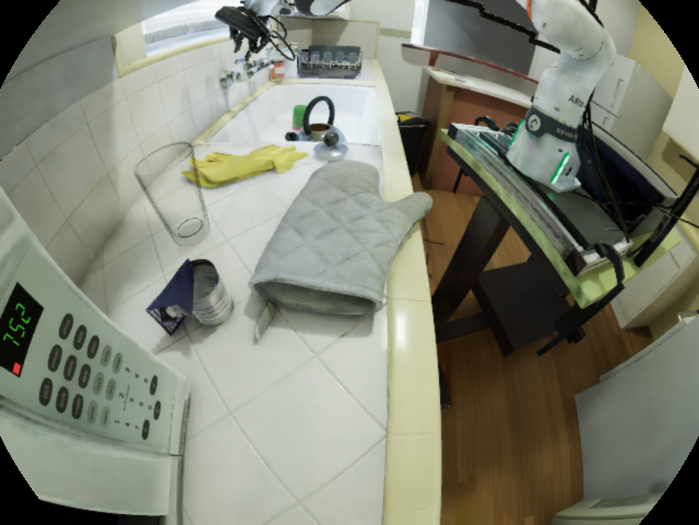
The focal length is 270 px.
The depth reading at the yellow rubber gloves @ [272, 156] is 503 mm.
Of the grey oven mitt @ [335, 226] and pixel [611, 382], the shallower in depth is the grey oven mitt @ [335, 226].
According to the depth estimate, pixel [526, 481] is 747 mm from the camera.
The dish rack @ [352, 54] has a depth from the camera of 996 mm.
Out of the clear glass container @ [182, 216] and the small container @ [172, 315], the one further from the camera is the clear glass container.
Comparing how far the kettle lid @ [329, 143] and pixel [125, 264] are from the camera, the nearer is pixel [125, 264].
